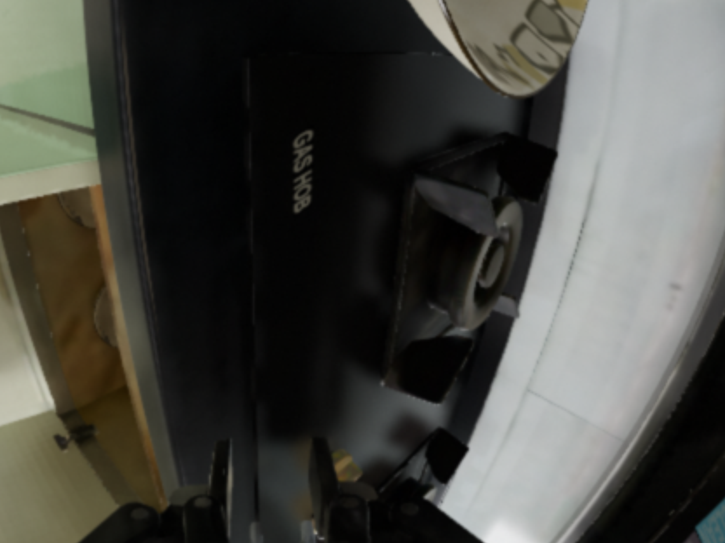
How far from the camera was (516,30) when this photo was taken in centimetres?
19.8

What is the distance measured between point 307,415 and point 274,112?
239 millimetres

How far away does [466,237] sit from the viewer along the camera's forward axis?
15.71 inches

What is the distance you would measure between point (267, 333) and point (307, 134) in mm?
121

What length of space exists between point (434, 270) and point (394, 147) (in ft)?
0.42

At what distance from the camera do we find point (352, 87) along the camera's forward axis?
266mm

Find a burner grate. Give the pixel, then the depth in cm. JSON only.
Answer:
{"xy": [441, 354], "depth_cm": 42.7}

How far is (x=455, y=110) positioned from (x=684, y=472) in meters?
0.50

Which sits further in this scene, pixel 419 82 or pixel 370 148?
pixel 419 82

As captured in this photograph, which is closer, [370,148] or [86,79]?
[86,79]

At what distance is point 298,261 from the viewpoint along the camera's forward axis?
28.3 cm

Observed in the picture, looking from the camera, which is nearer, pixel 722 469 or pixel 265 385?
pixel 265 385

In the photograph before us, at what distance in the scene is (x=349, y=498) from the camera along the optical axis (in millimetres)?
132

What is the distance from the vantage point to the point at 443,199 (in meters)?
0.35

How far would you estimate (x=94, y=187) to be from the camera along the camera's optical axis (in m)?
0.42

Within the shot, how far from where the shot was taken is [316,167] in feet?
0.87

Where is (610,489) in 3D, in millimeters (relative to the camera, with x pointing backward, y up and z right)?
(-576, -302, 375)

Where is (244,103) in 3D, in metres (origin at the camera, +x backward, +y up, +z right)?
(-0.211, 0.081, -0.054)
